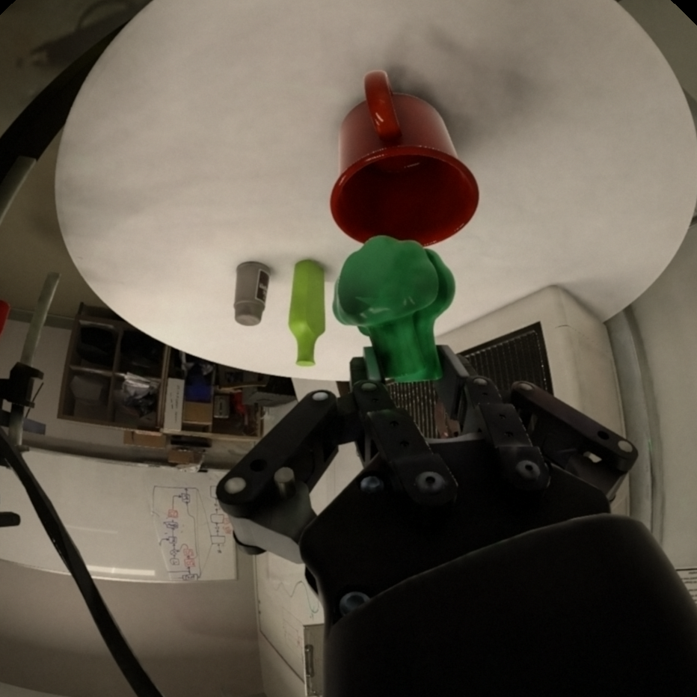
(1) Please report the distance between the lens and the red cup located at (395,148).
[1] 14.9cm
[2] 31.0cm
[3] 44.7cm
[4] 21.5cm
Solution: [1] 14.9cm
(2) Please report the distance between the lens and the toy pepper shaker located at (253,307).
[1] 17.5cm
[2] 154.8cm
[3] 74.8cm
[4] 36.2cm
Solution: [4] 36.2cm
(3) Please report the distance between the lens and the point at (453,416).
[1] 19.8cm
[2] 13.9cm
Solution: [2] 13.9cm
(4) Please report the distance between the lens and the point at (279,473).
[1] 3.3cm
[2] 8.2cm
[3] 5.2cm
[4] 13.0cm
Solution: [2] 8.2cm
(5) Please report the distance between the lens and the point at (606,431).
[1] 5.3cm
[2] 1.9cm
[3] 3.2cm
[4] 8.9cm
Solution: [4] 8.9cm
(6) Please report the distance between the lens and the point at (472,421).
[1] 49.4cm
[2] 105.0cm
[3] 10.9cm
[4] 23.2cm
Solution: [3] 10.9cm
